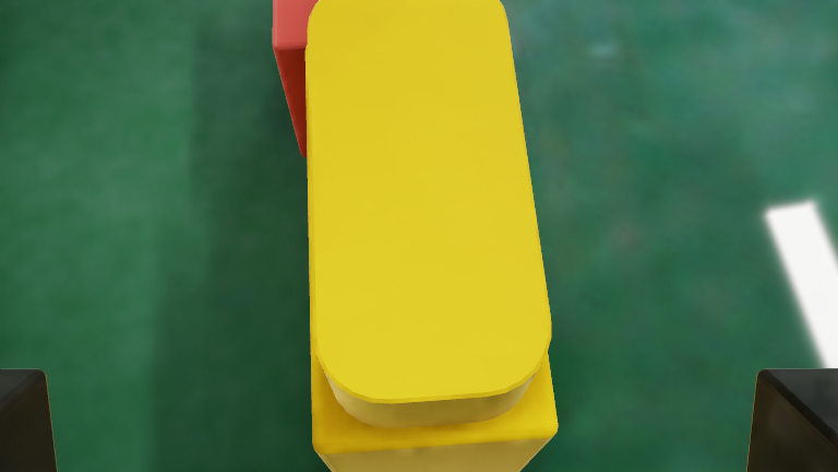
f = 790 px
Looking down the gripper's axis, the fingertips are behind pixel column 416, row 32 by 32 mm.
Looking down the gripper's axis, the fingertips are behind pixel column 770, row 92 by 94 mm.
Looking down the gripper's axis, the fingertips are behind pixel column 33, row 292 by 67 mm.
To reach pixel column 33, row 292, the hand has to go left.
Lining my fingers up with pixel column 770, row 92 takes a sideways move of 76 mm to the right.
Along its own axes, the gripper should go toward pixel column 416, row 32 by 1 mm to the right and 43 mm up.
